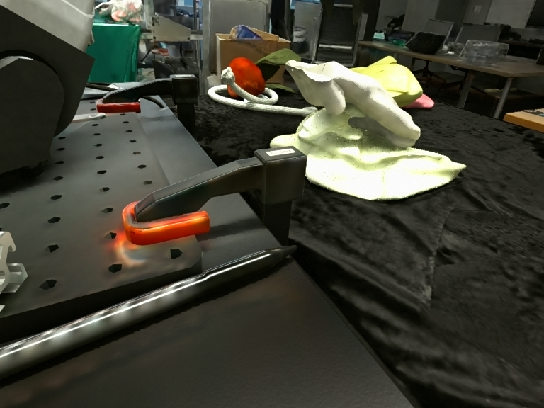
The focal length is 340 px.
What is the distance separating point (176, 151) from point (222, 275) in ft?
0.570

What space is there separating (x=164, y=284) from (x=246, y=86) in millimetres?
572

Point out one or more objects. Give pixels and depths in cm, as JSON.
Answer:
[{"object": "white cloth", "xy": [386, 112], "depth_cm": 38.3}, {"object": "dark rod", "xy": [40, 351], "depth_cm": 11.8}]

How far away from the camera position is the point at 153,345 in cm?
13.1

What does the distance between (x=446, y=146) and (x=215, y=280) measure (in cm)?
50.1

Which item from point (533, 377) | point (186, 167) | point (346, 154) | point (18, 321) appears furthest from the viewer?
point (346, 154)

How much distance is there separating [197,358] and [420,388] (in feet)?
0.433

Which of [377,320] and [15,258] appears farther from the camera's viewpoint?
[377,320]

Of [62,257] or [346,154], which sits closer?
[62,257]

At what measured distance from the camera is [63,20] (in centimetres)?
19.6

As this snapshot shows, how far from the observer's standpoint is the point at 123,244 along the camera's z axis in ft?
0.535

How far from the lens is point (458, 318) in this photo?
22.9 cm

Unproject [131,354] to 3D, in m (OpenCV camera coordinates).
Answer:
(-0.053, 0.056, 0.128)

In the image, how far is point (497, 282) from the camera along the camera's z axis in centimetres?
26.9

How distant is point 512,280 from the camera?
271mm

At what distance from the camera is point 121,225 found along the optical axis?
0.176m

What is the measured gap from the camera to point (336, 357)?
0.130 m

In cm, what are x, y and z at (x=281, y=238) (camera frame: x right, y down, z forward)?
(0.6, 2.2, 21.9)
